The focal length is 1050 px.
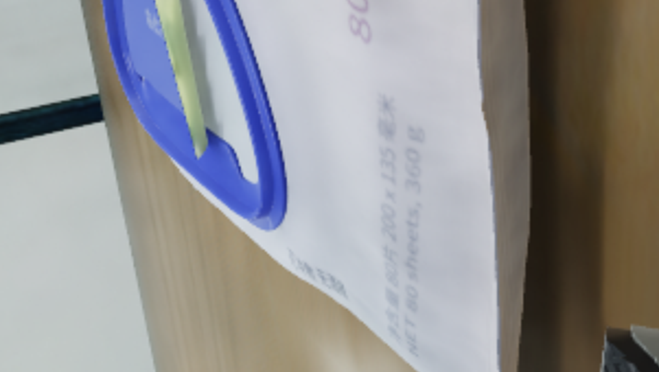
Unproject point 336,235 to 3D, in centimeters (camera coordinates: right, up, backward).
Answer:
(0.1, -1.0, -21.1)

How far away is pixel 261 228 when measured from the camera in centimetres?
24.1

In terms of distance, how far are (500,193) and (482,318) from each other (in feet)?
0.09

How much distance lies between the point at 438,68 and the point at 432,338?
0.176ft

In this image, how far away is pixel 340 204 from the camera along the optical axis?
0.20m

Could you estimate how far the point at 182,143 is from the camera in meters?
0.28

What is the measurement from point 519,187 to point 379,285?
4.1 centimetres

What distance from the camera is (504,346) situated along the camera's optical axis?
0.571 ft

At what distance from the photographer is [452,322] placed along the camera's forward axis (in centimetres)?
18.6

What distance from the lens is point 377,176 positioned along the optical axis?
18.6 cm

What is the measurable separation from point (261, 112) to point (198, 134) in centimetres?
3.8

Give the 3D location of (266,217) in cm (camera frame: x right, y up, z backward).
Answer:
(-1.4, -0.7, -23.6)

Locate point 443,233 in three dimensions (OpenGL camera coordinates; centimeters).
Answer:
(2.0, -0.8, -18.0)

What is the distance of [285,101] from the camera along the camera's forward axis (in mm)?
208

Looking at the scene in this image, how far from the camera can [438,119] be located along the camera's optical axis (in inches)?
6.70

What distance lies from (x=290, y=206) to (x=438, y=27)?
73mm

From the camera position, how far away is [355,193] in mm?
196
